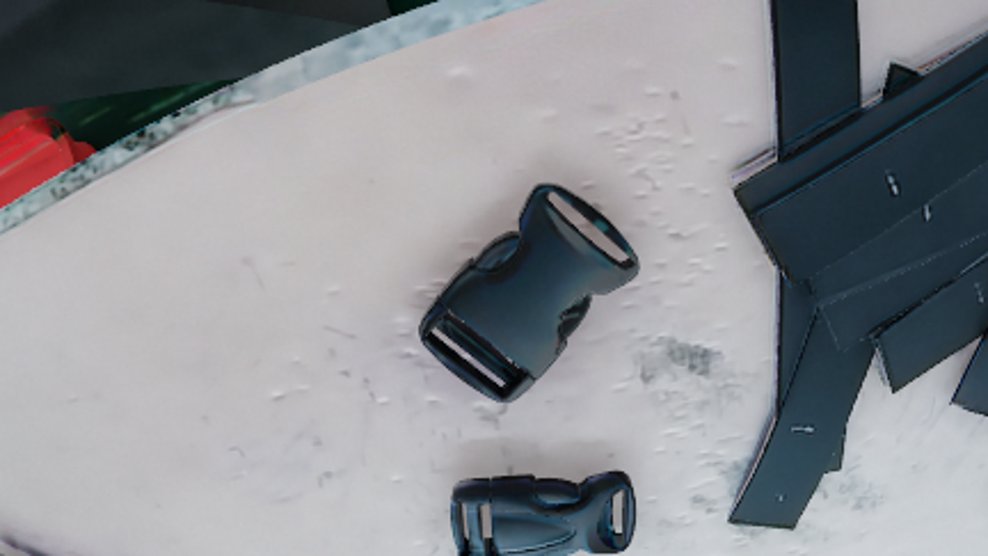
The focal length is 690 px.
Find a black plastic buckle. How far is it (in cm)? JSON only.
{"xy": [531, 298], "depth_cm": 14.1}
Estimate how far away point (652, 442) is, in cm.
16.6
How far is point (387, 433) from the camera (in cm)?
16.3
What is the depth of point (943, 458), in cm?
17.3
